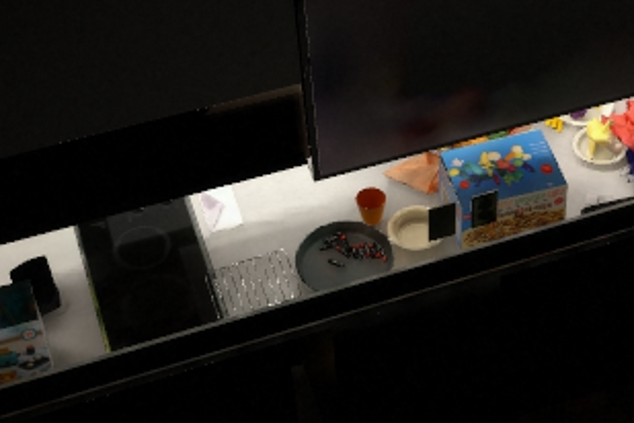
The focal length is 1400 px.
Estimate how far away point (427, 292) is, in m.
3.523
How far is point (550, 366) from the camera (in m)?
4.030
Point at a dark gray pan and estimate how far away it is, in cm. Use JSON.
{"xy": [317, 276], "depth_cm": 353.9}
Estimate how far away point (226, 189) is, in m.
3.748
